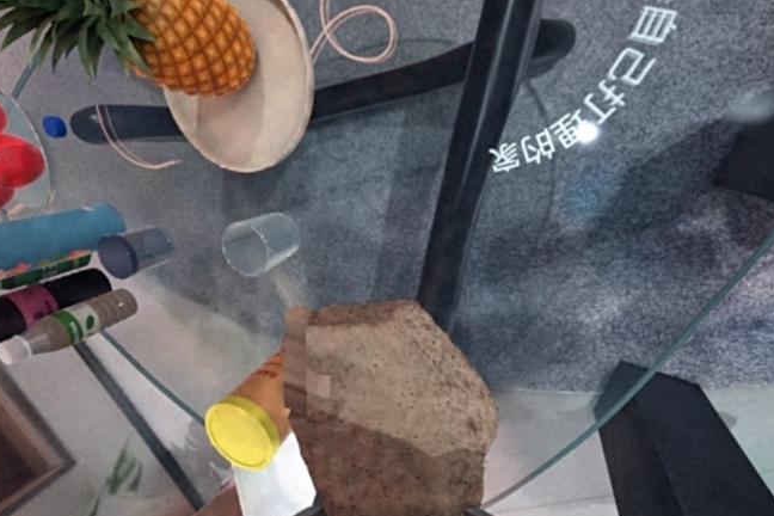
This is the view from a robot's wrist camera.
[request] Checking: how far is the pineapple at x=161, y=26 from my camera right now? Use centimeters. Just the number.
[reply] 30.1
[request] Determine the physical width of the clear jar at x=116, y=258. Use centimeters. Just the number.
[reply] 5.7
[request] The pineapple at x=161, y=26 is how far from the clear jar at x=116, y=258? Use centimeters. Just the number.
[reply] 30.9
